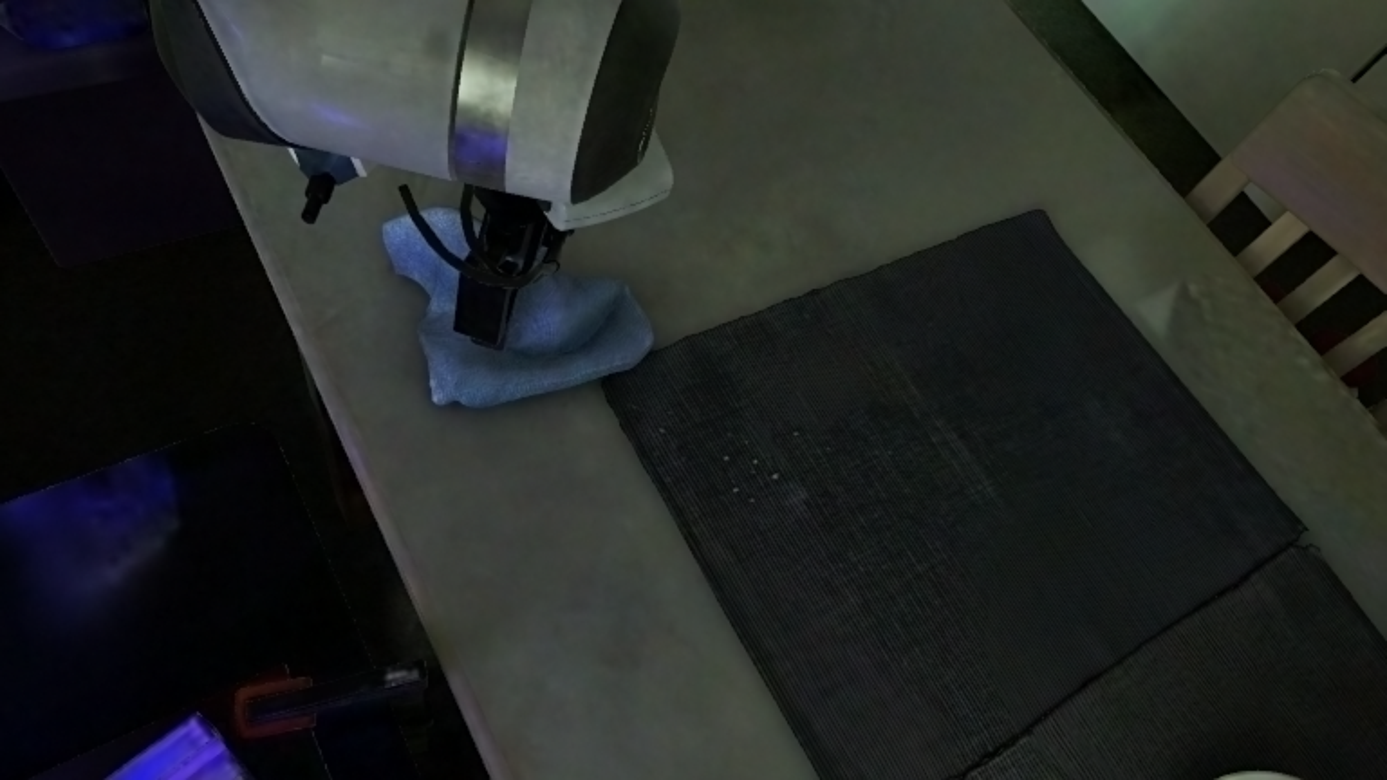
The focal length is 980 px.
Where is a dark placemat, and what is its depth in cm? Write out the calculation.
Location: (1055, 497)
Endpoints: (847, 278), (1083, 687)
Apparent size = √((1083 − 847)² + (687 − 278)²) = 472 px
Physical size ≈ 33.4 cm
Depth = focal length × physical size ÷ apparent size = 980 × 33.4 ÷ 472 = 69.3 cm
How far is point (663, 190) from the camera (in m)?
0.479
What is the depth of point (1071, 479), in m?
0.717
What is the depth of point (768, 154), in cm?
81.2
